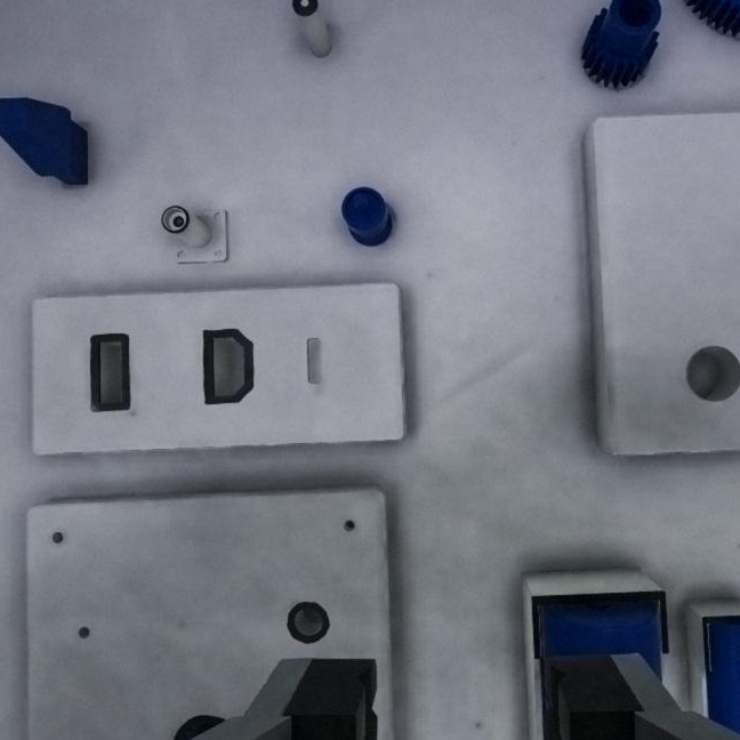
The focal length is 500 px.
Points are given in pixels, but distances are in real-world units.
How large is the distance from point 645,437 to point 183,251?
16.0 cm

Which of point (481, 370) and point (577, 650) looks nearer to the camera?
point (577, 650)

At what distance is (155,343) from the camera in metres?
0.172

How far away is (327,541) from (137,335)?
88mm

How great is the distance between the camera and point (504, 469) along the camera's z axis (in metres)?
0.159

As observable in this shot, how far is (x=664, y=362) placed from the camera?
0.141 m

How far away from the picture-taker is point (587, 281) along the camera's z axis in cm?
15.8

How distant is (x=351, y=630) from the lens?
15.6cm

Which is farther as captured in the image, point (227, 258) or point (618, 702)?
point (227, 258)

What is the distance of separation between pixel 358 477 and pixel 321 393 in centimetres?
3.1

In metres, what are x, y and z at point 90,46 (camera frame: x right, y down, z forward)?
(-0.092, -0.110, 0.192)

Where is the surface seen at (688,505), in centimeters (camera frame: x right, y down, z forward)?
(10.4, 4.4, 14.9)

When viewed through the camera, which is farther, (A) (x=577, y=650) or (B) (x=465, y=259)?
(B) (x=465, y=259)

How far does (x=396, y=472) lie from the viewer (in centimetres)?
16.5

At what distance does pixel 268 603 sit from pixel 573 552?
98 mm

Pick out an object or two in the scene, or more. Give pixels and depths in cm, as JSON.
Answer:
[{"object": "blue block", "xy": [64, 149], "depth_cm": 17.7}]

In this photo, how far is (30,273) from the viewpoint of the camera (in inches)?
7.49

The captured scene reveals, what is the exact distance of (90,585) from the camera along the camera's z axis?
170 millimetres
